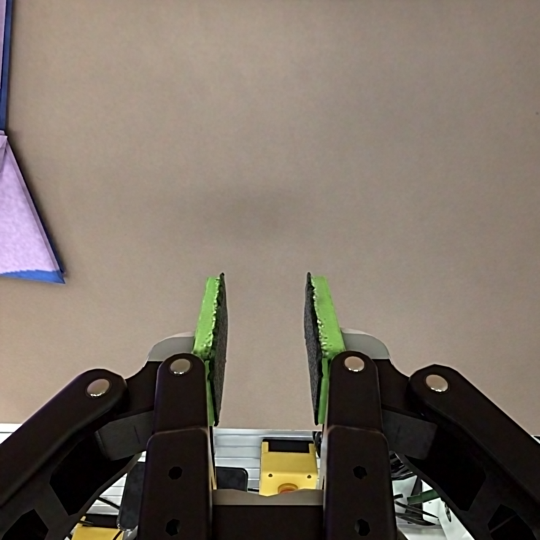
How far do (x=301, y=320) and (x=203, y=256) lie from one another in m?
0.079

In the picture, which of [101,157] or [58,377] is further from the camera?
[58,377]

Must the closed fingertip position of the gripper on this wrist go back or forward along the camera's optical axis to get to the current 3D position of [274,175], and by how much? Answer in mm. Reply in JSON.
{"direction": "forward", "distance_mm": 70}

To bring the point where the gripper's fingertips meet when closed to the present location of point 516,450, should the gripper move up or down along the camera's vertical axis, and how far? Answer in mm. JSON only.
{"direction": "down", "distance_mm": 25}

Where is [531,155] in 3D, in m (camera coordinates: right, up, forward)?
(0.138, 0.061, 0.207)

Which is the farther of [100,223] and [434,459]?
[100,223]

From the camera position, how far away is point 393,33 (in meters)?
0.178

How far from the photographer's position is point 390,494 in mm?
68

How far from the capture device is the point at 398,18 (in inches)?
6.91

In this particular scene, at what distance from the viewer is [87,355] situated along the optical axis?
0.914 feet

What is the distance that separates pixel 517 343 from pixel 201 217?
0.232 meters

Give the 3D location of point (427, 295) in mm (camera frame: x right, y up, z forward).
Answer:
(101, -16, 252)

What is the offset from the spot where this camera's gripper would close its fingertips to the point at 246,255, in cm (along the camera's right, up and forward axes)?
(-1.4, 1.9, 9.6)

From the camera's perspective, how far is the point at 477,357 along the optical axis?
28.0 cm

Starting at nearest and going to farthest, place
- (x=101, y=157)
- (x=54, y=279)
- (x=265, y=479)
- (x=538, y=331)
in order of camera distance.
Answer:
1. (x=101, y=157)
2. (x=54, y=279)
3. (x=538, y=331)
4. (x=265, y=479)

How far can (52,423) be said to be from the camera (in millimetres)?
84

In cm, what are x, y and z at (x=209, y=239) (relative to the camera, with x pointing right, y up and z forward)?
(-3.6, 1.8, 23.2)

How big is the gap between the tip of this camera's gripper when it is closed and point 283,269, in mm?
102

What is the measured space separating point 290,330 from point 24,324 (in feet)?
0.589

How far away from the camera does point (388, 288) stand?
25.0cm

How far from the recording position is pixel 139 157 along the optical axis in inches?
8.15

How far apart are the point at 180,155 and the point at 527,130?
179mm

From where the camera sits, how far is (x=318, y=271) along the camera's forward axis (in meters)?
0.243

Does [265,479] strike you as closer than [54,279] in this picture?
No

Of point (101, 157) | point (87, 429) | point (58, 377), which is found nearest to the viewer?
point (87, 429)

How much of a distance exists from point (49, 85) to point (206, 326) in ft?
0.517

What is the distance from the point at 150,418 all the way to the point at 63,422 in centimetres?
1.9
